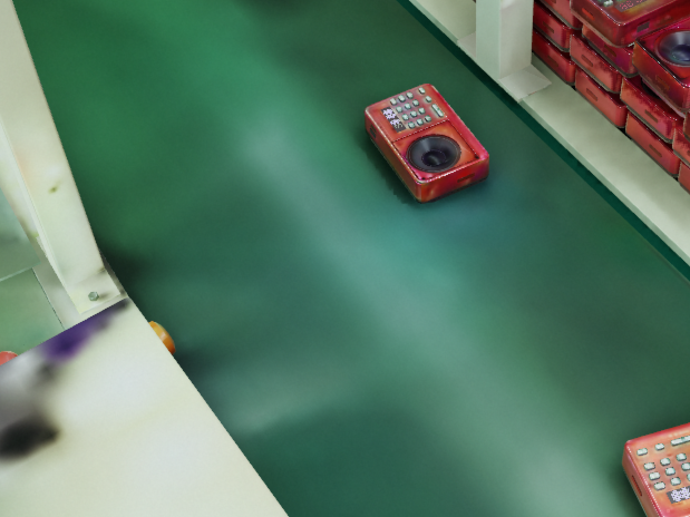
Please report the distance between the lens and the rectangular box at x=58, y=498.
=> 0.750 m
How far does the camera sit from the spot at pixel x=427, y=456?
=> 0.942 m
Report the point-to-point distance between the rectangular box at x=58, y=498 and the spot at pixel x=628, y=95.
=> 0.604 m
From the camera, how far is the spot at pixel x=657, y=33?
=> 1.023 m
whether the spot at pixel x=628, y=95 is farther from the viewer than the spot at pixel x=470, y=12
Return a boolean.
=> false
